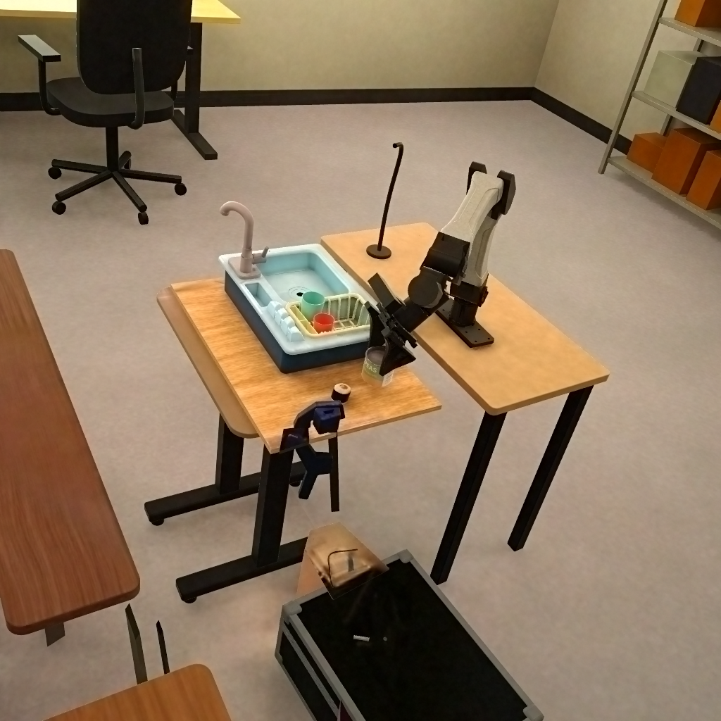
Operator: Could you estimate how far the spot at pixel (x=522, y=339) is from the camera?
Robot: 1.90 meters
Operator: Now find how far the yellow dish rack located at (x=303, y=325) is from the spot at pixel (x=522, y=339).
Robot: 0.61 meters
Operator: Depth to the yellow dish rack located at (x=303, y=325), please.
Robot: 1.59 meters
Operator: The blue clamp located at (x=314, y=464) is it farther from camera than the blue toy sink located at (x=293, y=272)?
Robot: no
Operator: From where this photo was taken, how far away is the spot at pixel (x=333, y=249)?
Robot: 2.12 meters
Operator: please estimate depth for the spot at pixel (x=492, y=227)
Robot: 1.65 meters
Operator: Compute the depth of the spot at pixel (x=331, y=363) in camera coordinates.
Robot: 1.64 meters
